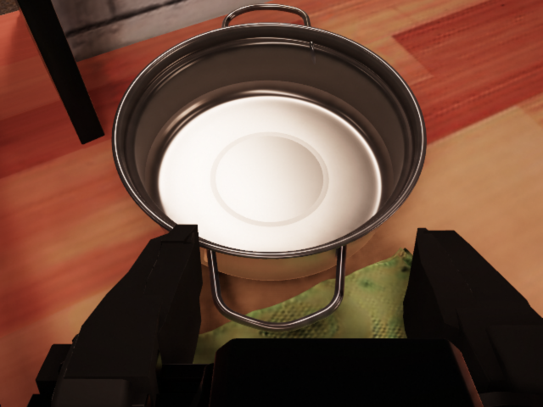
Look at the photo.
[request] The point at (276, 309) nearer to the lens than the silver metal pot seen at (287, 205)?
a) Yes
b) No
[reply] a
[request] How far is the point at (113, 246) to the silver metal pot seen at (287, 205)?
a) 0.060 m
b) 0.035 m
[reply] a
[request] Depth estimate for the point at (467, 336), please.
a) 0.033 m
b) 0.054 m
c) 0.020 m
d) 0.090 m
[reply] d
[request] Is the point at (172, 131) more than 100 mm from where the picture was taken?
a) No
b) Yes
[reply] b
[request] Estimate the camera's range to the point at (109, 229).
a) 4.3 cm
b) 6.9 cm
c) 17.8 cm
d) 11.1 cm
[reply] c
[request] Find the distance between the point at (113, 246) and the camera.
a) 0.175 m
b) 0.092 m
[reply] a
